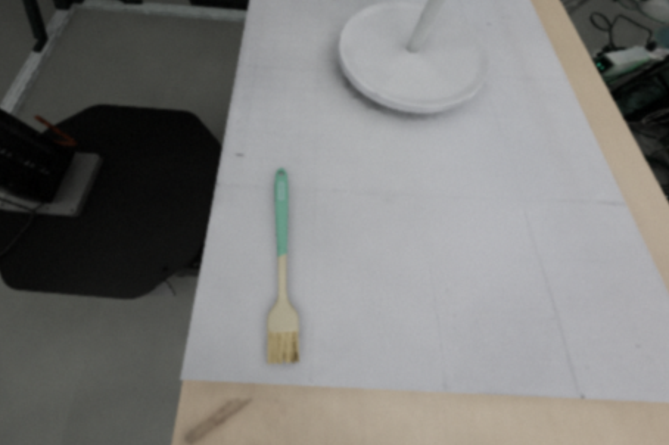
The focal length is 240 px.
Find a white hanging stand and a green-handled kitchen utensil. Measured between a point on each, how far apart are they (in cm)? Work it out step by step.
White hanging stand: at (388, 67), depth ≈ 32.1 cm
Green-handled kitchen utensil: at (285, 330), depth ≈ 22.8 cm
Gap across the image ≈ 33.3 cm
Depth gap = 32.1 - 22.8 = 9.3 cm
Straight-line distance = √(gap across the image² + depth gap²) = √(33.3² + 9.3²) = 34.6 cm
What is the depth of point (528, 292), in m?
0.252
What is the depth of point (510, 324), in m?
0.240
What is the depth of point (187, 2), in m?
1.361
